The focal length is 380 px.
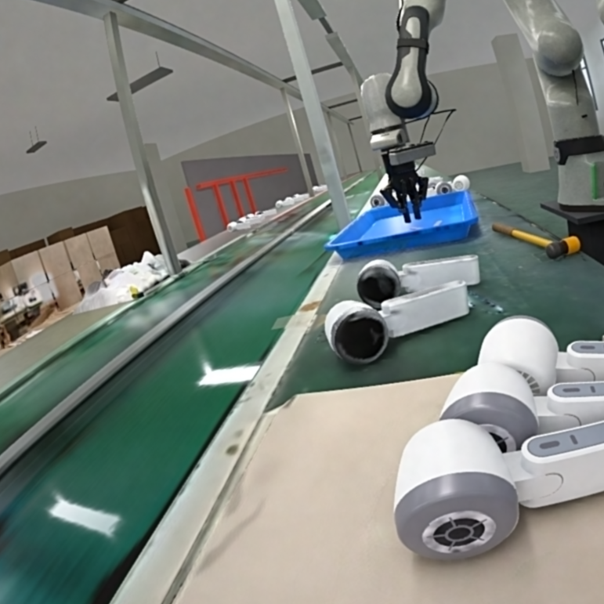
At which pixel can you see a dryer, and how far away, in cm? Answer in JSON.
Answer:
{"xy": [446, 516], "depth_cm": 13.9}

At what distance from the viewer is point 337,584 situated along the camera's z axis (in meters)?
0.164

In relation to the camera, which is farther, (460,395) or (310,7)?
(310,7)

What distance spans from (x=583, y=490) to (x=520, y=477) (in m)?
0.043

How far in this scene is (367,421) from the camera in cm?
29.2

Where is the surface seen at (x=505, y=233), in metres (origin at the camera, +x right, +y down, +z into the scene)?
(0.379, -0.124, 0.637)

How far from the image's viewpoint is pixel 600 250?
0.648 metres

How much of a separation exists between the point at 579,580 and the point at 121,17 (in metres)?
1.894

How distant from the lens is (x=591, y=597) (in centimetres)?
10.0

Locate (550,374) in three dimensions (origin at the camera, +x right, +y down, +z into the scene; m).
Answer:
(0.155, 0.049, 0.203)

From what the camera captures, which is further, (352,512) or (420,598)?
(352,512)

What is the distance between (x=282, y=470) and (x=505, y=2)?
3.037 feet

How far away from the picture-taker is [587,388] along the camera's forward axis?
0.173 metres

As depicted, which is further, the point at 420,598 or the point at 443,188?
the point at 443,188

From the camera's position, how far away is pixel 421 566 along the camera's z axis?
0.159m

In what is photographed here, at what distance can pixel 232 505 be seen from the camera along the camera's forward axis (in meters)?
0.243

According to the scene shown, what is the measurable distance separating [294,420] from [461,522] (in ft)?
0.654

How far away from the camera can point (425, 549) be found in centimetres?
15.1
